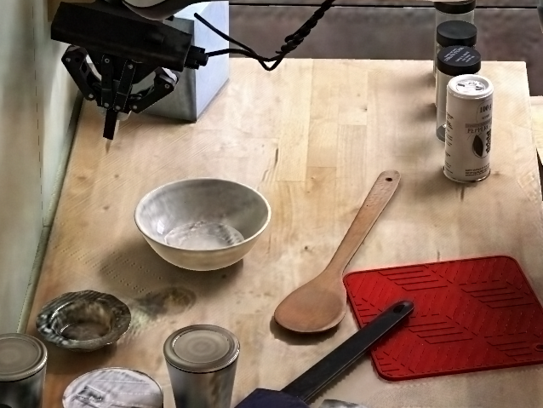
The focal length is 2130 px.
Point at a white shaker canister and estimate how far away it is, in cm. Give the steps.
Position in the image: (460, 156)
Edges: (466, 183), (470, 74)
Apparent size = √((470 - 466)² + (183 - 74)²) = 109 px
True size ≈ 12.2 cm
Depth = focal length × true size / apparent size = 2130 × 12.2 / 109 = 238.4 cm
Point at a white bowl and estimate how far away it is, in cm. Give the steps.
Position in the image: (199, 205)
Edges: (136, 224), (268, 224)
Apparent size = 268 - 136 = 132 px
True size ≈ 13.7 cm
Depth = focal length × true size / apparent size = 2130 × 13.7 / 132 = 221.1 cm
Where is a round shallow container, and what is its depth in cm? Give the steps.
Position in the image: (62, 321)
Edges: (36, 327), (130, 315)
Apparent size = √((130 - 36)² + (327 - 315)²) = 95 px
True size ≈ 9.5 cm
Depth = focal length × true size / apparent size = 2130 × 9.5 / 95 = 213.0 cm
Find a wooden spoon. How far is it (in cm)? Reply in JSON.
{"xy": [326, 291], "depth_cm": 217.7}
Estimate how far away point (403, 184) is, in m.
2.37
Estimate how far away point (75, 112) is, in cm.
253.5
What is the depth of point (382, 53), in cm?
285.9
